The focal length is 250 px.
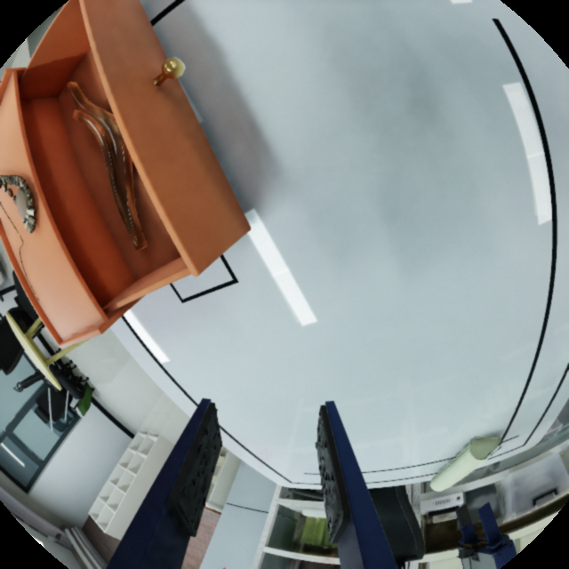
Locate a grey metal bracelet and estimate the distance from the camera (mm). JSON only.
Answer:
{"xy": [25, 206], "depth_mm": 95}

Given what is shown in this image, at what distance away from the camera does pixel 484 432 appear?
22.3cm

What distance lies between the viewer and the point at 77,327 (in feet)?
0.507

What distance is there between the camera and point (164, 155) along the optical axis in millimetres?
94

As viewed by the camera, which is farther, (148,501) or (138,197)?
(138,197)

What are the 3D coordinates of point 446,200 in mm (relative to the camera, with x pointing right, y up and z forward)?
(99, 51, 122)

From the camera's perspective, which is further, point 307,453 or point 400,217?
point 307,453

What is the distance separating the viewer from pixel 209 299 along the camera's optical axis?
20.2 cm

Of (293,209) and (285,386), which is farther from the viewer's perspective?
(285,386)

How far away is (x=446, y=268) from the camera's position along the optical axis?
0.142m

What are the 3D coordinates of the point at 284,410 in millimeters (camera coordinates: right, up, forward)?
(1, -147, 262)

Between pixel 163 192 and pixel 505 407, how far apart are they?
1.300ft

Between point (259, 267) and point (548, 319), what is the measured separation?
0.891 ft

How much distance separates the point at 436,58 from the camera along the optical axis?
7.9 centimetres

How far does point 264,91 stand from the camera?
0.115 meters

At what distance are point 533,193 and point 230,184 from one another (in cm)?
21.2

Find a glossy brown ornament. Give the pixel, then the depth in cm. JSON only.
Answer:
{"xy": [109, 139], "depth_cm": 12.4}

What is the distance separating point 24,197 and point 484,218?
1.013ft

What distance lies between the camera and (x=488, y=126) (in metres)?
0.090
